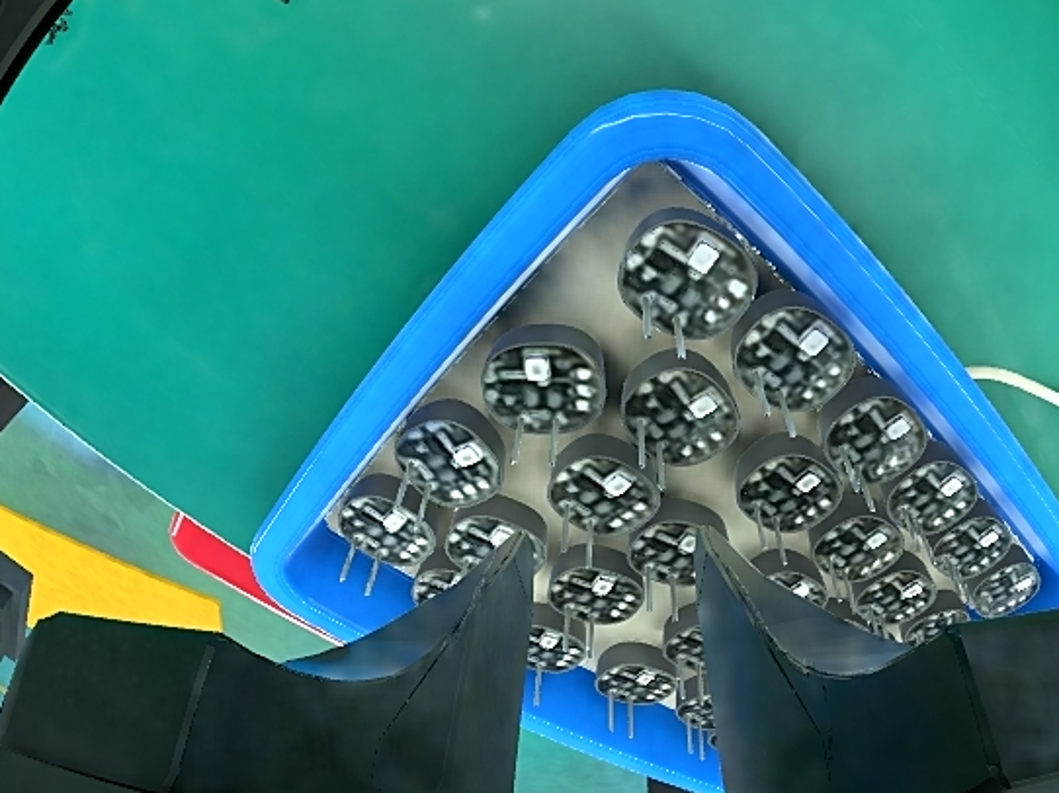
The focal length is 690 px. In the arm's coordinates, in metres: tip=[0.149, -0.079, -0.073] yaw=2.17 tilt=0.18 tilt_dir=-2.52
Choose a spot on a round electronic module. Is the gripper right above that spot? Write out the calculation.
Round electronic module: pixel (923, 502)
Where the gripper would land: (610, 458)
Offset right in the image ≈ 0.083 m
Offset up in the image ≈ -0.019 m
Image right, in the arm's axes = (cos(yaw), sin(yaw)) = (cos(2.17), sin(2.17)) = (-0.564, 0.826)
Image up, in the arm's axes = (-sin(yaw), cos(yaw)) = (-0.826, -0.564)
Move = offset right · image right + offset up · image up = 0.083 · (-0.564, 0.826) + (-0.019) · (-0.826, -0.564) = (-0.031, 0.079) m
Target = tip + move = (0.149, -0.079) + (-0.031, 0.079) = (0.118, 0.000) m
Distance to move = √((-0.031)² + 0.079²) = 0.085 m
Lined up (within 0.02 m)? 0.085 ≥ 0.02, so no
